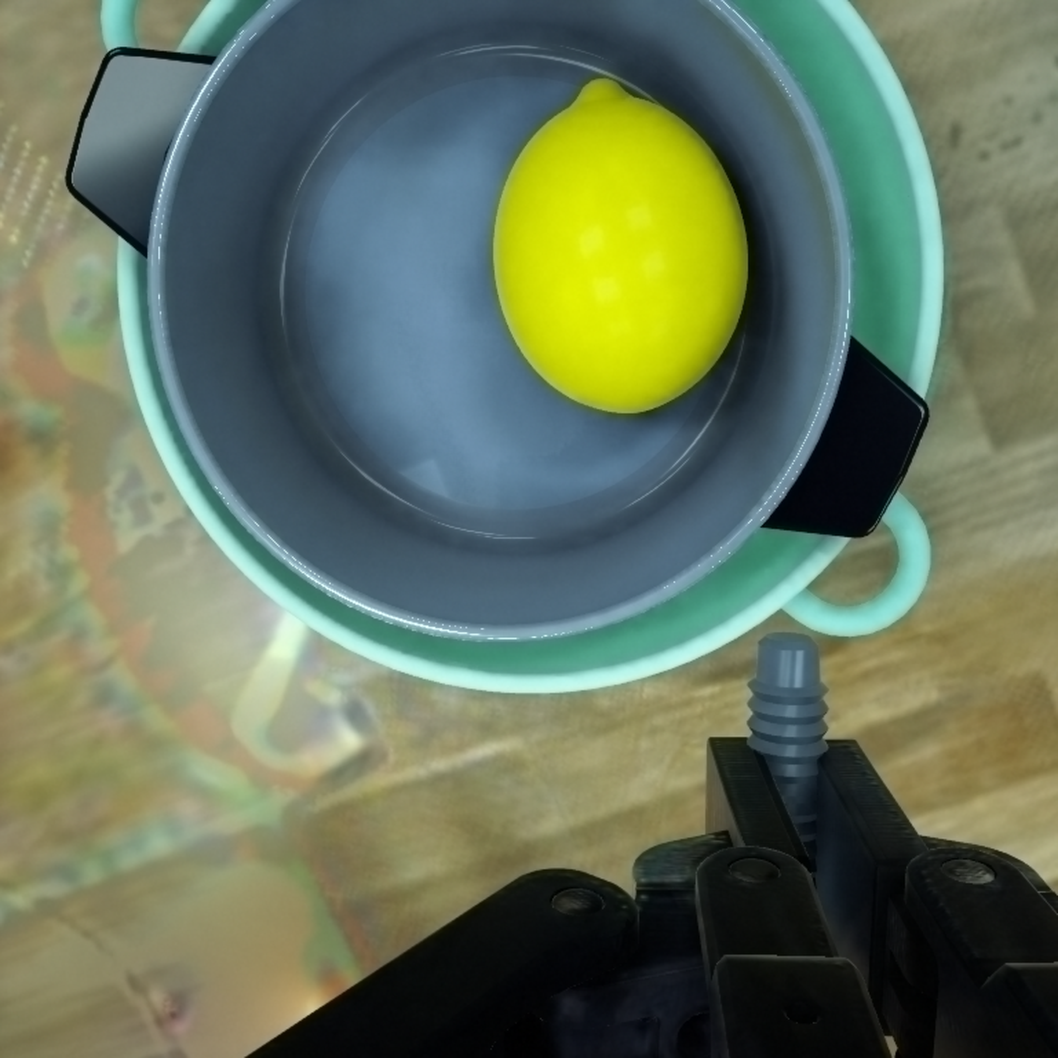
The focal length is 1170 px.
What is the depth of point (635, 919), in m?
0.112
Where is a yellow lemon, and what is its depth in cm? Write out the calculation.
Pixel: (604, 175)
Opposite edges: (519, 155), (720, 355)
Span in pixels = sqrt((720 - 519)**2 + (355 - 155)**2) = 284 px
Real span ~ 5.4 cm
Depth = focal length * real span / span in pixels = 1170 * 5.4 / 284 = 22.2 cm
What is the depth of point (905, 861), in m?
0.126
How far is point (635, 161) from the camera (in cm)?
21.0
